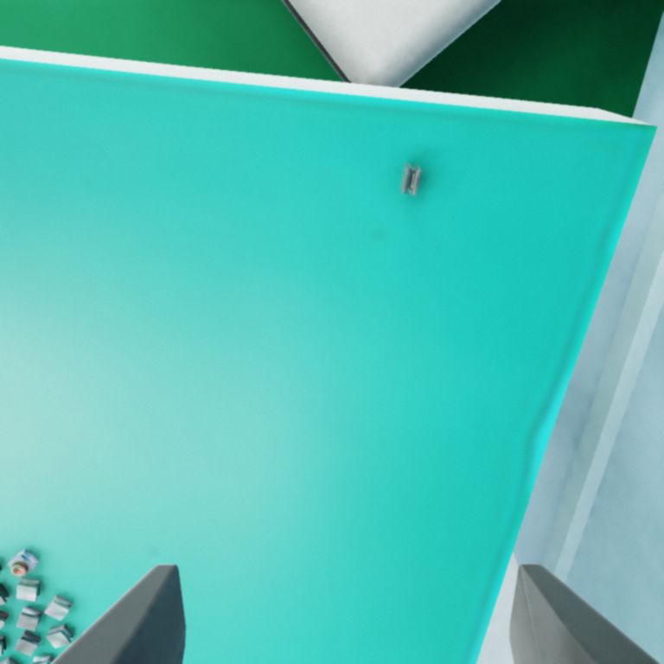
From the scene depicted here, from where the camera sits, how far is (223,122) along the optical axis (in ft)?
0.45

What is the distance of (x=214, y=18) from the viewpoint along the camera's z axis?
2.639ft

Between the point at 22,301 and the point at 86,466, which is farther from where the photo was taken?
the point at 86,466

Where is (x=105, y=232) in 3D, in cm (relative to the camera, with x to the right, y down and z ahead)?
(-5.2, -2.3, 14.8)

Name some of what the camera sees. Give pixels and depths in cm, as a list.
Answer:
- square component (24, 589): 18.9 cm

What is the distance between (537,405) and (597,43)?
2.644 feet

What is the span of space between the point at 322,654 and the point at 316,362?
0.10 m

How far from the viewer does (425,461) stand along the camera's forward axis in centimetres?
17.5

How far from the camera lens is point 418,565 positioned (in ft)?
0.62

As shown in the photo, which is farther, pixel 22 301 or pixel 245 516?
pixel 245 516

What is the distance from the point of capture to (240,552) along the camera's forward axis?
0.19 meters

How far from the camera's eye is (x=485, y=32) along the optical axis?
2.665 feet

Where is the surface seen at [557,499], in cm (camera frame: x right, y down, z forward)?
(33.9, 25.1, 97.6)

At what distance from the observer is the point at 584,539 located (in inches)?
34.45

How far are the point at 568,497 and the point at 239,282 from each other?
0.85m

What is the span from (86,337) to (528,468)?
0.12 m

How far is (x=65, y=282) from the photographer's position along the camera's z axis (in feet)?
0.50

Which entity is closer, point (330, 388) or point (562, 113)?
point (562, 113)
